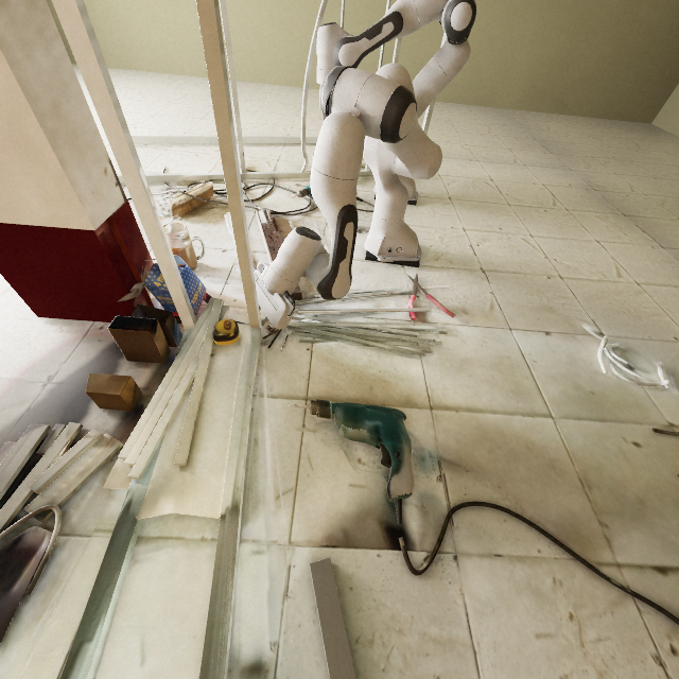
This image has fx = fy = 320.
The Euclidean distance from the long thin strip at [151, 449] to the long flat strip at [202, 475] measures 12 cm.
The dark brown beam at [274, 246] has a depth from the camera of 116 cm.
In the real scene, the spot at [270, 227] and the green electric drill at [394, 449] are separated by 97 cm, point to point.
